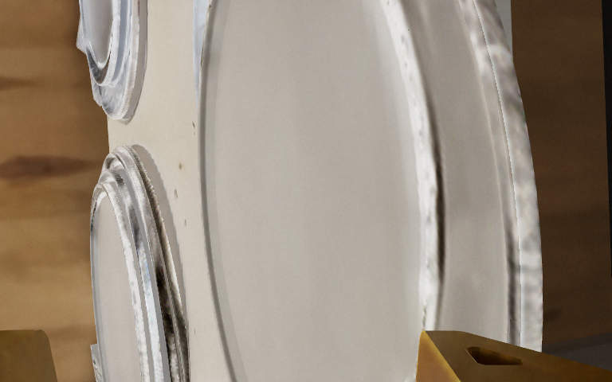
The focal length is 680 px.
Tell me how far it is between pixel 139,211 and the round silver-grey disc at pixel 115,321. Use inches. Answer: 5.6 in
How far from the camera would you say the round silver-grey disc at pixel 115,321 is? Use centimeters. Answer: 64.2 cm
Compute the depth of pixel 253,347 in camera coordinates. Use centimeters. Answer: 31.7 cm
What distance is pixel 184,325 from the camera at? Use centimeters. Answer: 47.9 cm
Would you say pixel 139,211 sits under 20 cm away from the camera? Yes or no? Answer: no
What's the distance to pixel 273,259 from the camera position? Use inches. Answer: 11.1 in
